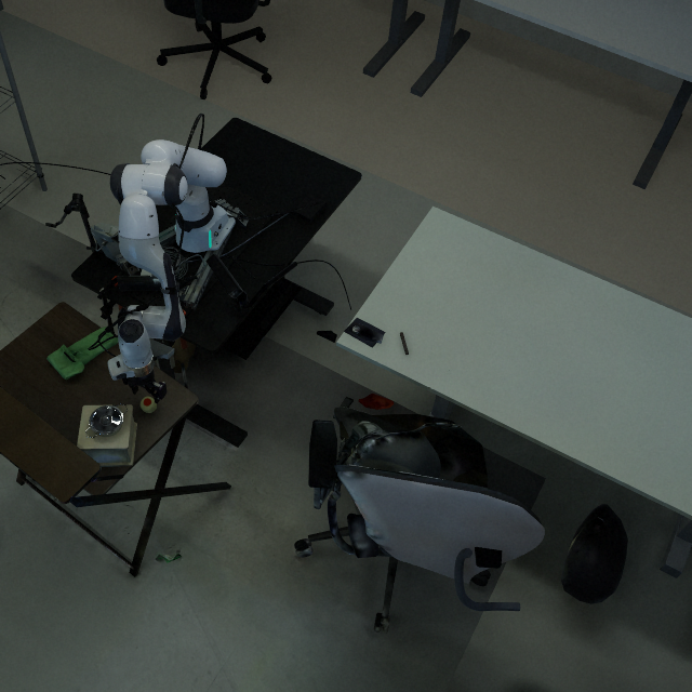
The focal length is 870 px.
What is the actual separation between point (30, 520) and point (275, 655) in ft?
3.445

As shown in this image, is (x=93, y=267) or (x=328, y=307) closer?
(x=93, y=267)

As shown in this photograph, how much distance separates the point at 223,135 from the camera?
3.436 metres

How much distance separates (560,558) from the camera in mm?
3304

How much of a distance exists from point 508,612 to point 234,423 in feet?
4.252

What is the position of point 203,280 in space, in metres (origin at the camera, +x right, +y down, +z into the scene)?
(-0.481, -0.221, 2.935)

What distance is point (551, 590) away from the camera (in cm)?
322.9

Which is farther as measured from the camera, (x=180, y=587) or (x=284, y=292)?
(x=284, y=292)

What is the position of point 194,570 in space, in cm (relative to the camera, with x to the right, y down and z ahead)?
(-55.7, 82.3, 318.2)

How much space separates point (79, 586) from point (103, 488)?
0.742 m

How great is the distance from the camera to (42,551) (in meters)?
3.183

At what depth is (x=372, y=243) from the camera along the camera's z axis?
4.153 metres

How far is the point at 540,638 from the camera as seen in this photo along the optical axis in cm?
312.4

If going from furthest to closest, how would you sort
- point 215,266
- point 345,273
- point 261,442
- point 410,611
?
point 345,273 > point 261,442 > point 410,611 > point 215,266

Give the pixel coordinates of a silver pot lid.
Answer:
(112, 420)

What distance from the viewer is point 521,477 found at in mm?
3491

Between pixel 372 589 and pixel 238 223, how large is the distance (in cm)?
142.5

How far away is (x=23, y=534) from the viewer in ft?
10.548
